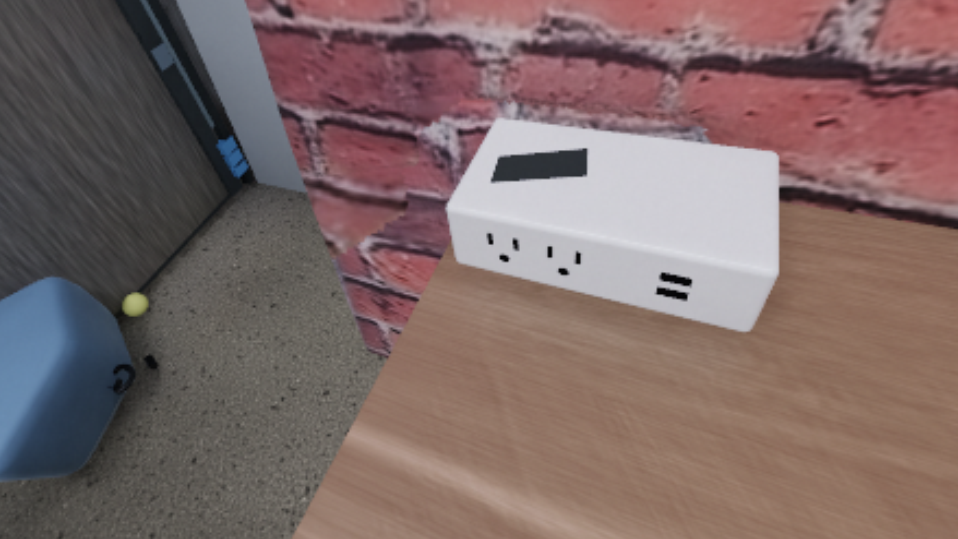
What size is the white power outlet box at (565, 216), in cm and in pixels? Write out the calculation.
Physical span ≈ 13.7 cm
Endpoints: (448, 202), (778, 244)
Apparent span = √((778 - 448)² + (244 - 202)²) = 333 px
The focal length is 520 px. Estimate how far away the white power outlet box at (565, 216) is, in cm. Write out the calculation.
Distance from the camera = focal length × physical span / apparent span = 520 × 13.7 / 333 = 21.4 cm
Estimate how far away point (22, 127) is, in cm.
117.8
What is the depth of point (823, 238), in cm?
25.5
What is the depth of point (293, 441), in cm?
117.7
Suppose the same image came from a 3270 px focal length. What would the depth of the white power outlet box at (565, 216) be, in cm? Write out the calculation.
Distance from the camera = focal length × physical span / apparent span = 3270 × 13.7 / 333 = 134.5 cm
